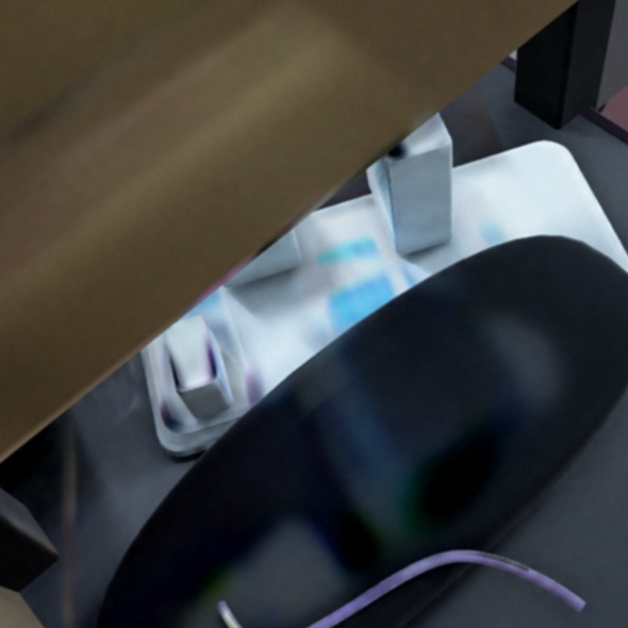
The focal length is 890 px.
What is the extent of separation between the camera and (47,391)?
330 millimetres

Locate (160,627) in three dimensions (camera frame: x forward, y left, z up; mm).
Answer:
(349, 60, -123)

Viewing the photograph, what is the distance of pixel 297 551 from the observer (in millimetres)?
350

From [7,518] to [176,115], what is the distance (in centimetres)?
20.0

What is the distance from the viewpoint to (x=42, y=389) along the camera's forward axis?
12.88 inches

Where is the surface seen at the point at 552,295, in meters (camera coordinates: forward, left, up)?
(0.387, -0.103, 0.008)

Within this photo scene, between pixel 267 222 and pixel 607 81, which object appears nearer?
pixel 267 222

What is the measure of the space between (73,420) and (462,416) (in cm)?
21.1

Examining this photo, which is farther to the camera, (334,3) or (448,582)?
(448,582)

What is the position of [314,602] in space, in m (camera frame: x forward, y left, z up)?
(0.342, 0.000, -0.111)

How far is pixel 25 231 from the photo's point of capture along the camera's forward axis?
27.3cm

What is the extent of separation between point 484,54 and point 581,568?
227 mm

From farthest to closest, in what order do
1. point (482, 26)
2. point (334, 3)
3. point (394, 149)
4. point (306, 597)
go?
point (394, 149)
point (482, 26)
point (306, 597)
point (334, 3)

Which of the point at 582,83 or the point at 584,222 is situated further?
the point at 582,83

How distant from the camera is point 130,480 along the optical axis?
442mm

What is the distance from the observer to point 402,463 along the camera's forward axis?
357 millimetres

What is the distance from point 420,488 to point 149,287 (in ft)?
0.430

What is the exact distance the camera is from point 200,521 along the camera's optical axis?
1.199 ft

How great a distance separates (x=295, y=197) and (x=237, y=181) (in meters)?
0.037

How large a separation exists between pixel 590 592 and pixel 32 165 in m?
0.287

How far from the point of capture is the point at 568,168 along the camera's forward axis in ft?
1.557

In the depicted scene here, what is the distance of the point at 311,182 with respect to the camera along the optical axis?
358 mm

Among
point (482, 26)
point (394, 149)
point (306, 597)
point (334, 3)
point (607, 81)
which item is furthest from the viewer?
point (607, 81)
